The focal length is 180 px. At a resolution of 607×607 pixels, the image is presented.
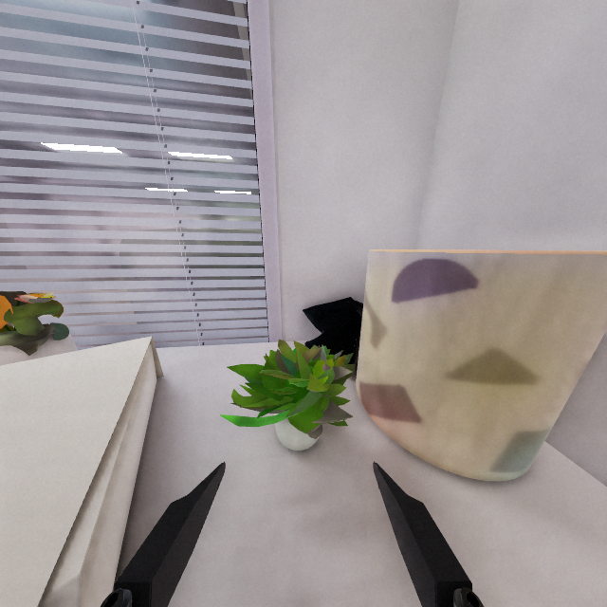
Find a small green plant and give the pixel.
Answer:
[291,386]

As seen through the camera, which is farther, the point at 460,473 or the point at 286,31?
the point at 286,31

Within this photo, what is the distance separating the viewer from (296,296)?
37.0cm

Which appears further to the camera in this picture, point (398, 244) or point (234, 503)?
point (398, 244)

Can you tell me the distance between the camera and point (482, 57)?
23.9 centimetres

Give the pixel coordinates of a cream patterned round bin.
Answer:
(481,394)

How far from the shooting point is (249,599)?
10.1 cm

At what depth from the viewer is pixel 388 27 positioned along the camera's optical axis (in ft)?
0.869

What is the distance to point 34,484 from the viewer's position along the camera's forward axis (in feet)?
0.323

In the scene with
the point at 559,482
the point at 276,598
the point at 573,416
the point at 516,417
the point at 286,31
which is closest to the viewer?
the point at 276,598

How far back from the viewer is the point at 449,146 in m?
0.290

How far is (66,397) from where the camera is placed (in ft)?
0.493

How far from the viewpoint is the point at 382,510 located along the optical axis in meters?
0.136

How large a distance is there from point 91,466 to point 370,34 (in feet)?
1.869

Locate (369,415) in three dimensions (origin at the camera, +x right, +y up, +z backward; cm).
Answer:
(7.9, -13.4, -21.3)

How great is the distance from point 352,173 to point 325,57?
15.4cm

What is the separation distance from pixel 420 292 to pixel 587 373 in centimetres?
18.8

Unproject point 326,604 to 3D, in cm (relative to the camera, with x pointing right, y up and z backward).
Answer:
(1.3, -16.9, -10.0)

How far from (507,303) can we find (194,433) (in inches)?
11.55
